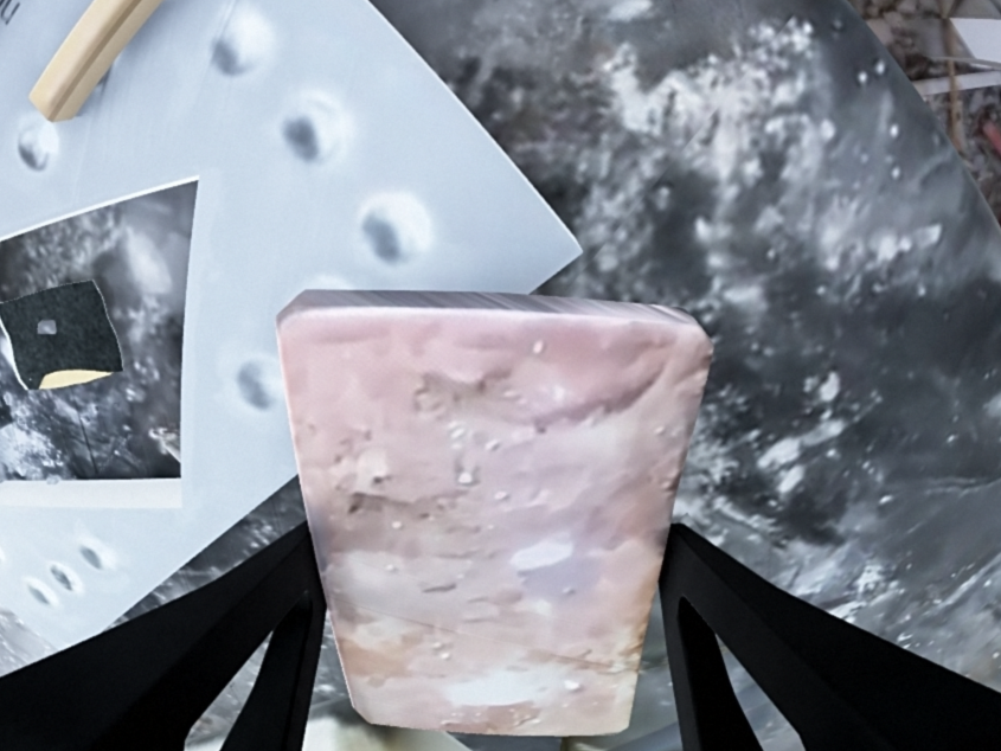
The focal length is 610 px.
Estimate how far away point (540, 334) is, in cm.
8.6
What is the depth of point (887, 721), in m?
0.04
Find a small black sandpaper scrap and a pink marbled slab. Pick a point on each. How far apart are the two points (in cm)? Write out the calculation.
Small black sandpaper scrap: pixel (92, 353), depth ≈ 13.5 cm
Pink marbled slab: pixel (539, 509), depth ≈ 9.9 cm
Offset in the image plane ≈ 11.5 cm
Depth offset = 13.5 − 9.9 = 3.6 cm
Total distance = √(offset in the image plane² + depth offset²) = √(11.5² + 3.6²) = 12.1 cm
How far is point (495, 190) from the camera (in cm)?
11.1
